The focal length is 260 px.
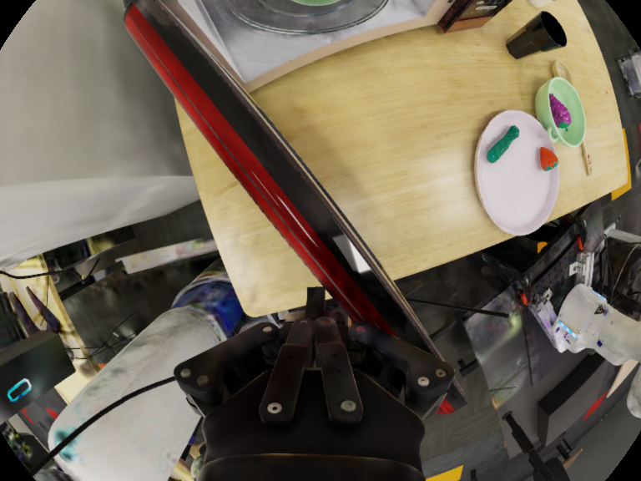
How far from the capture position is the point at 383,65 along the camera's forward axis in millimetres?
354

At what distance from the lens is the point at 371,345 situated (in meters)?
0.115

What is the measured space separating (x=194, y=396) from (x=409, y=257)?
0.408m

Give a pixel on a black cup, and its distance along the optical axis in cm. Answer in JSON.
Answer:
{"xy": [527, 40], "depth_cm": 26.2}

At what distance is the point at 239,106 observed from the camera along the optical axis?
4.08 inches

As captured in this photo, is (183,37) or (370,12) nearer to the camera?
(183,37)

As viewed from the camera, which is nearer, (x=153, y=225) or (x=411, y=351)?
(x=411, y=351)

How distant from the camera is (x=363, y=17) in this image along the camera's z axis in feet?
0.896

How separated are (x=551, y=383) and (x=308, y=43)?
125.6 cm

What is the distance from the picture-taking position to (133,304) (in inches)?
53.78

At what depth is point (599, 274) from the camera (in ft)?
1.589

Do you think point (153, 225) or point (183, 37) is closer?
point (183, 37)

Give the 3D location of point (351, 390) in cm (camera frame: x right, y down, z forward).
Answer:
(1.2, 5.5, 8.3)

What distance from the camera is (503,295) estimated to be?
0.493 metres

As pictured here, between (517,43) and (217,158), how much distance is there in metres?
0.625

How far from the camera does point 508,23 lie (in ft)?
1.019

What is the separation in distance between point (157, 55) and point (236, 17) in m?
0.309

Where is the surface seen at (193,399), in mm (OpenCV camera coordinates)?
(-55, 68, 86)
